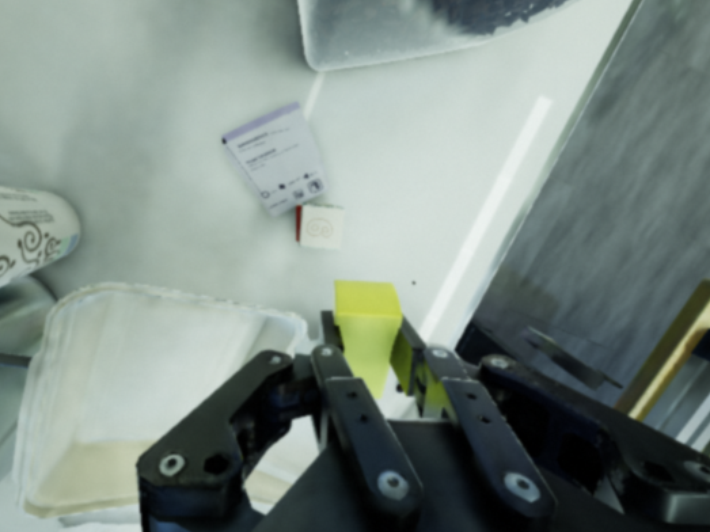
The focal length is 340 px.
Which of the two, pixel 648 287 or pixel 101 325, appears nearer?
pixel 101 325

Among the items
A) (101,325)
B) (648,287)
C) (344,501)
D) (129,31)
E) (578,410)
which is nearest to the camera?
(344,501)

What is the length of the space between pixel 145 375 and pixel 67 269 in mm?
131

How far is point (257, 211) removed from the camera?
11.13 inches

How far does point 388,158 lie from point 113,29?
9.60 inches

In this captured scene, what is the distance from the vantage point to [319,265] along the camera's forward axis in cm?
30.4

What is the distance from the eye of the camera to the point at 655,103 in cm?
127.0

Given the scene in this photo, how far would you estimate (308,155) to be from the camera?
0.276 meters

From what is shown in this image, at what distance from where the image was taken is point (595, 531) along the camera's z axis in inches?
2.97

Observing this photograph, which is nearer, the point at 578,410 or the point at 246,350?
the point at 578,410

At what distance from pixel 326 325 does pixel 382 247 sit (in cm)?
17.1

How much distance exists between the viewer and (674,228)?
1.393 m

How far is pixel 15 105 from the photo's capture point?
0.740 ft

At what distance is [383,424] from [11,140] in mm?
359

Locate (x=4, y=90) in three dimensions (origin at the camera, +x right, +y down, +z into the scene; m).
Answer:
(-0.287, -0.144, 0.222)

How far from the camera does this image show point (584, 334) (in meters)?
1.439

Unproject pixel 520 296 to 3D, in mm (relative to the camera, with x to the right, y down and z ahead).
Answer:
(566, 108, 1356)
